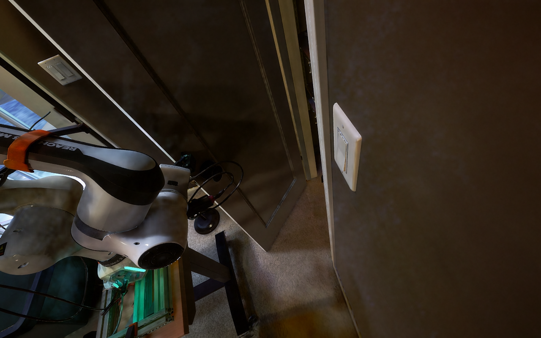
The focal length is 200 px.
What's the 3D distance the surface at (394,326) to the surface at (295,31)? Roughly is fine. -> Roughly 0.96 meters.
Camera distance of the surface at (413,14)? Roughly is fine. -> It's about 0.11 meters away.
Depth reading at the surface at (316,70)? Roughly is fine. -> Approximately 0.27 meters.
